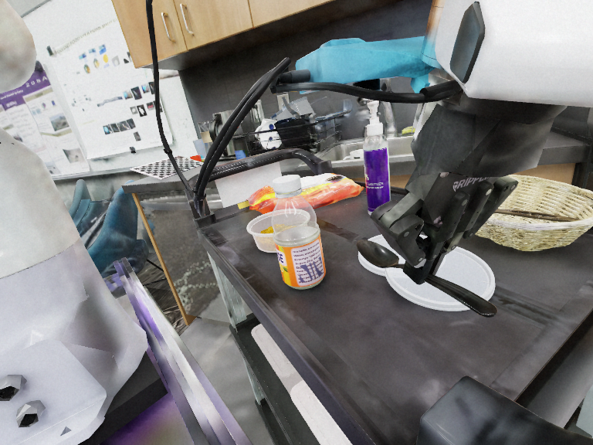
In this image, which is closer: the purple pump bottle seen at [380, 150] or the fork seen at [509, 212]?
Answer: fork
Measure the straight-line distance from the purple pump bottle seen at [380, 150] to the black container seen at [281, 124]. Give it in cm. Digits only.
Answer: 74.8
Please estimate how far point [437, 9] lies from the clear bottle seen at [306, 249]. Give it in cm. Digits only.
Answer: 25.6
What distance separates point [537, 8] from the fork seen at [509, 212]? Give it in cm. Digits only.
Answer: 39.9
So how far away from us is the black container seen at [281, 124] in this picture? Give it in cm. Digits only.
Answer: 115.3
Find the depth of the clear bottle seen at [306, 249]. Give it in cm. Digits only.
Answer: 34.2
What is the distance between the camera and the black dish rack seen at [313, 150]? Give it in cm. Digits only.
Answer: 114.4
